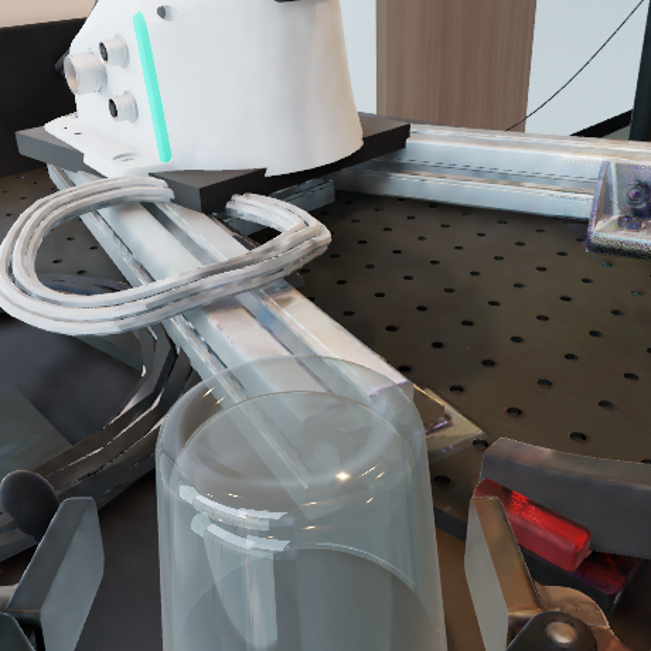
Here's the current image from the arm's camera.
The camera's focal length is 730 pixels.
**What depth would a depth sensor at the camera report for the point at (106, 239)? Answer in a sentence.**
The range from the camera to the point at (106, 239) is 417 mm.

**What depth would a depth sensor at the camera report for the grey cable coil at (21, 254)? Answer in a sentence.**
The range from the camera to the grey cable coil at (21, 254) is 319 mm.

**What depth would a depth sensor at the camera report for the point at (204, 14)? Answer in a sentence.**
The range from the camera to the point at (204, 14) is 364 mm.

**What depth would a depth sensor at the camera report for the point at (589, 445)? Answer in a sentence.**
The range from the camera to the point at (589, 445) is 263 mm.

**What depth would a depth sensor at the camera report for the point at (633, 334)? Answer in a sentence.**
The range from the camera to the point at (633, 334) is 331 mm.

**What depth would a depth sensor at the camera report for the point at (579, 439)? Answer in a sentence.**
The range from the camera to the point at (579, 439) is 270 mm.

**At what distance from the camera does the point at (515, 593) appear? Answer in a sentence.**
Seen from the camera, the point at (515, 593) lies at a depth of 138 mm.

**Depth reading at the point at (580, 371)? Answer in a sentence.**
Looking through the camera, the point at (580, 371) is about 306 mm away.

